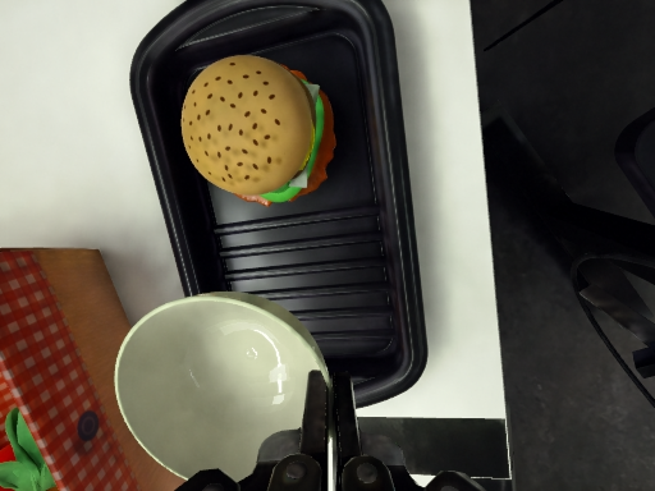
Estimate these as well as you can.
Is it the case that the toy hamburger located at 261,143 is closer to the camera than the point at 386,0?
1: Yes
2: No
1
More than 10 centimeters between the camera and the point at 649,186?
1: No
2: Yes
2
Tell me how far into the scene the point at 90,14 sits, measured from the camera.
1: 22.5 centimeters
2: 46.8 centimeters
3: 201.9 centimeters
4: 97.2 centimeters
1
